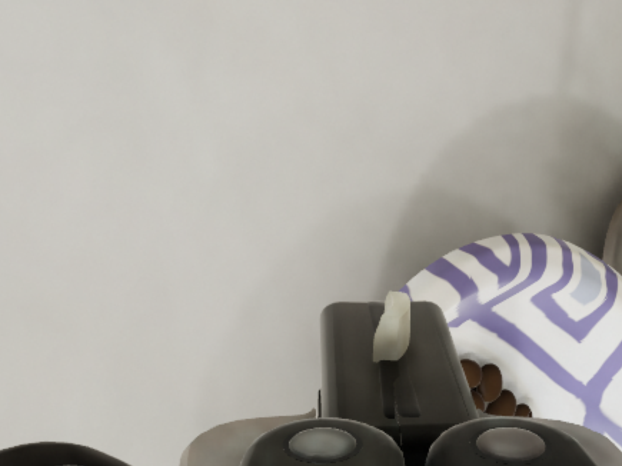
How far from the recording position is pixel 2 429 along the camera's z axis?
0.235m

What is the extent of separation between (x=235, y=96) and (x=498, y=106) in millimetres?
91

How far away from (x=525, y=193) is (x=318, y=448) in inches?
10.38

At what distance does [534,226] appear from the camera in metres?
0.343

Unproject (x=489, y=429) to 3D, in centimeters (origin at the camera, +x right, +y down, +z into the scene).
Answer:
(1.3, 1.5, 9.0)

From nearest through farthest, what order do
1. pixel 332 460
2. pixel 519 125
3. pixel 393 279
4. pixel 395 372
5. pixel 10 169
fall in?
pixel 332 460 < pixel 395 372 < pixel 10 169 < pixel 393 279 < pixel 519 125

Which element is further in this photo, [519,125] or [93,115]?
[519,125]

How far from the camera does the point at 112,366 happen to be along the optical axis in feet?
0.826

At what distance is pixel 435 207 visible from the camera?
12.47 inches

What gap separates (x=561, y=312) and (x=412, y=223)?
0.144 ft

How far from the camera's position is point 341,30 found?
0.297 meters

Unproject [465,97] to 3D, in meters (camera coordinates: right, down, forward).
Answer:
(0.041, -0.036, 0.326)

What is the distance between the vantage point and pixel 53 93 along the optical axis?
245 mm

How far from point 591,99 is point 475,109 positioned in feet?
0.171

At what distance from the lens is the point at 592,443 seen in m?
0.100

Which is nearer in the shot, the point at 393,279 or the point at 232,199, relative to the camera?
the point at 232,199

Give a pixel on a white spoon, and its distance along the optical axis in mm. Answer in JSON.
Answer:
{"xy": [396, 336], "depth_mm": 110}

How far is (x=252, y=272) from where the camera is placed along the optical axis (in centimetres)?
27.7
